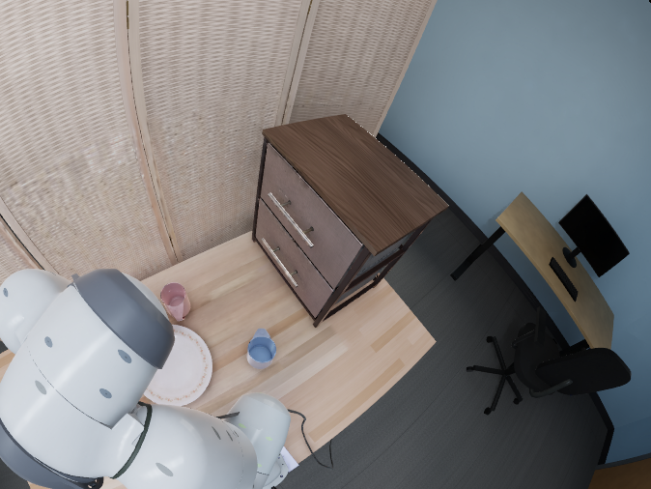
Straight-line distance, the pink cup seen at (175, 298) to the blue cup seen at (267, 347): 34.1cm.
Relative to the camera, the point at (404, 282) sits at a depth of 213.0cm.
The depth of the brown drawer cabinet seen at (347, 212) is 59.3cm.
In this image, the depth of the pink cup seen at (175, 298) is roughly 84.1cm.
In the real scene, the point at (348, 71) and the brown drawer cabinet seen at (347, 212) are separated by 51.1cm, point to point.
The blue cup seen at (267, 347) lies at roughly 83.7cm from the camera.
The nearer to the camera, of the point at (440, 482) and the point at (433, 207), is the point at (433, 207).
The point at (256, 211) lies at roughly 91.8cm from the camera.
